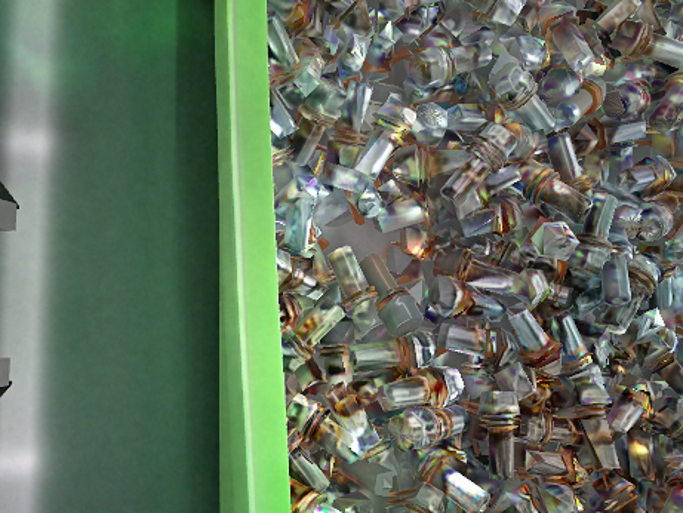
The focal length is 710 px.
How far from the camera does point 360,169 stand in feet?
0.836

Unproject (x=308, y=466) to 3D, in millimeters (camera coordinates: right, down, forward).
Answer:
(-11, 71, 241)

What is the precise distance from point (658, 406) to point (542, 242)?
81 mm

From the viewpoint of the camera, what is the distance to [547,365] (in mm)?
267

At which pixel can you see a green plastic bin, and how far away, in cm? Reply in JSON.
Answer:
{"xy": [245, 165], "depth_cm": 19.8}

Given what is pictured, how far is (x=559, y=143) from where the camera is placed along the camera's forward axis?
28.5 cm

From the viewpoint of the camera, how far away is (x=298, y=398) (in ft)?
0.822

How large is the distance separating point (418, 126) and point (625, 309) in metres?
0.107

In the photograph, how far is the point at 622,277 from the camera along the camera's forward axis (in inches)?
10.96

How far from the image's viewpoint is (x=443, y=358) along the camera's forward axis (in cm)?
28.2

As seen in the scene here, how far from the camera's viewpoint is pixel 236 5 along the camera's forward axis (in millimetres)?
202

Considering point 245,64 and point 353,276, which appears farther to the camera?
point 353,276

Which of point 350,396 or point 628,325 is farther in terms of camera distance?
point 628,325

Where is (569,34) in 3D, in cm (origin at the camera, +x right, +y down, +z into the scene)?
(8.7, -8.5, 28.2)

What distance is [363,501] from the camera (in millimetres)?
239

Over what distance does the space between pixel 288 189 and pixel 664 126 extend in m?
0.158

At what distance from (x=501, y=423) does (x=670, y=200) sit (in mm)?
123

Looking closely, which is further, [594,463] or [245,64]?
[594,463]
